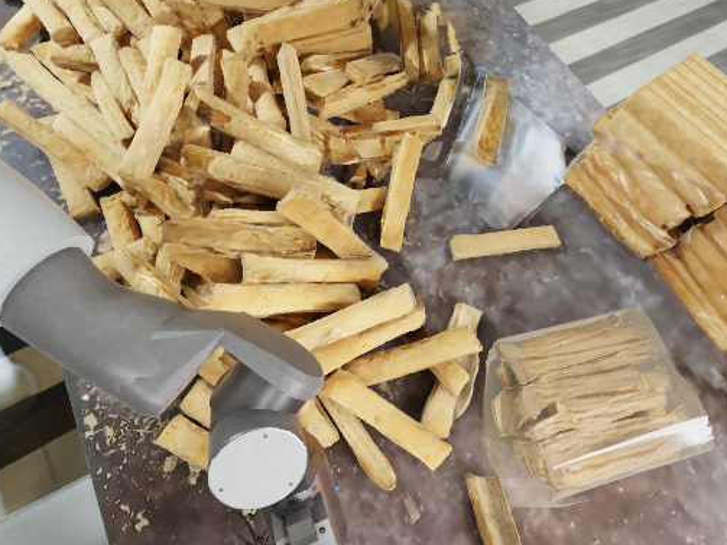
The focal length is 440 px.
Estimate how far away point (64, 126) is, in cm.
63.8
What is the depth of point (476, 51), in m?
0.90
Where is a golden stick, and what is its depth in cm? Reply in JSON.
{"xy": [487, 117], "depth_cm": 78.2}
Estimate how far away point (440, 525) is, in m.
0.53
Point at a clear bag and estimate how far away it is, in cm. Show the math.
Position in the image: (603, 391)
Opposite edges: (482, 434), (690, 384)
Size in the image = √((690 - 482)² + (434 - 384)²) = 214 px
Real size ≈ 27.1 cm
Depth = focal length · real size / size in the image = 440 · 27.1 / 214 = 55.7 cm
